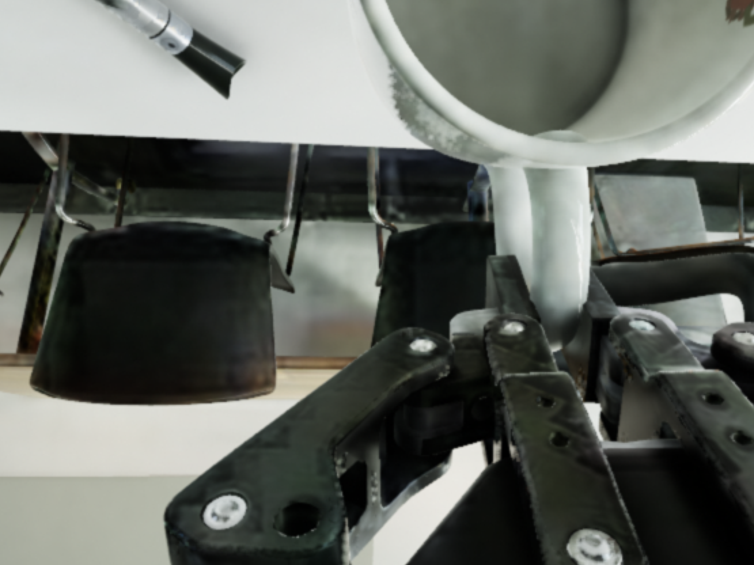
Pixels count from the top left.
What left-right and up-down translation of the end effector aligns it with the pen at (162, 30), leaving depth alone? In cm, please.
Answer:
left by 13.6cm, then up by 6.0cm
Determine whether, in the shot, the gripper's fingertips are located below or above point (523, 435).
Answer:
above
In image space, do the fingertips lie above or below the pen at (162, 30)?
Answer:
below
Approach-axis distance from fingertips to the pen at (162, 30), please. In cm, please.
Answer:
12.7cm
